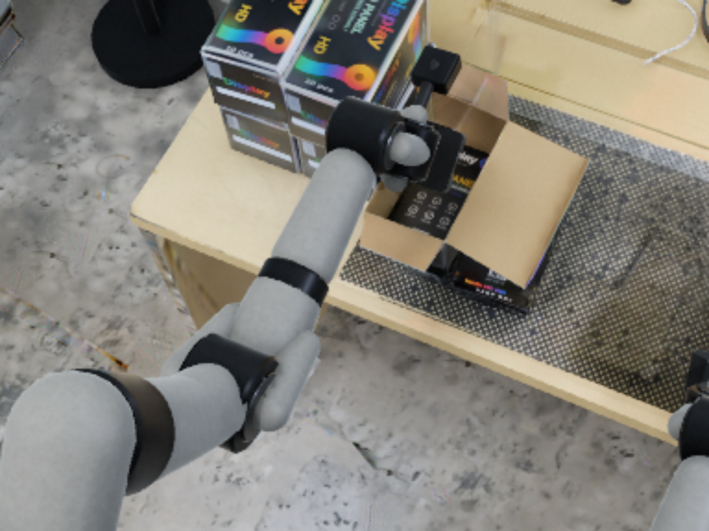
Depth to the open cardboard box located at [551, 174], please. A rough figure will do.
144 centimetres.

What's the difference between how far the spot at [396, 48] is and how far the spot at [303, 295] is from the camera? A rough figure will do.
26 centimetres.

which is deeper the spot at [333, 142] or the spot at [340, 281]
The spot at [340, 281].

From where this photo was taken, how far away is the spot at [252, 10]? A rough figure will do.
144 centimetres.

